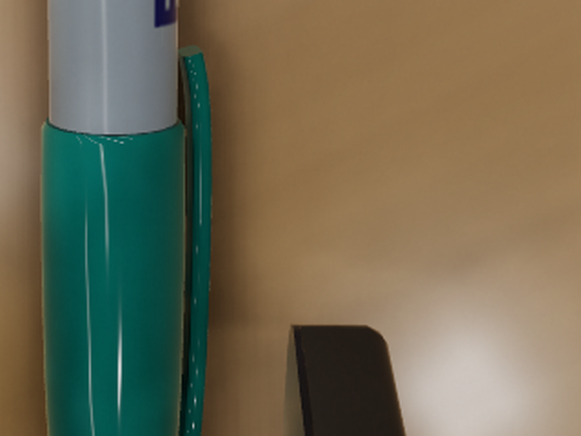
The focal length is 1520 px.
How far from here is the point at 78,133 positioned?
0.121m

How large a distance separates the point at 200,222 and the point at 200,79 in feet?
0.040

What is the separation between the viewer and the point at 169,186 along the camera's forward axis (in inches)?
4.86

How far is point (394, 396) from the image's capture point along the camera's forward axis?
10.3 centimetres

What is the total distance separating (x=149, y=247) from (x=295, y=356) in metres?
0.022

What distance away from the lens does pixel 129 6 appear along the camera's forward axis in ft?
0.386

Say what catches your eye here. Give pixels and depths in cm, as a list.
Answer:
- marker [129, 53]: 11.9 cm

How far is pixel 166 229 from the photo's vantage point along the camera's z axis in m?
0.124

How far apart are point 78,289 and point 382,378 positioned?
3.1cm

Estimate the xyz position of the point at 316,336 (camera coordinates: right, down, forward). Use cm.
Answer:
(0.2, 0.8, 10.8)

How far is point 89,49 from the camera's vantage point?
4.66 inches

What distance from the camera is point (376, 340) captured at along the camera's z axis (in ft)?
0.355

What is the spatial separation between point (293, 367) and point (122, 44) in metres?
0.029

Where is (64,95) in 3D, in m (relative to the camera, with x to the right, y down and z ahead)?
(-0.018, -0.010, 0.121)

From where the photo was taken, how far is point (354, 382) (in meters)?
0.104
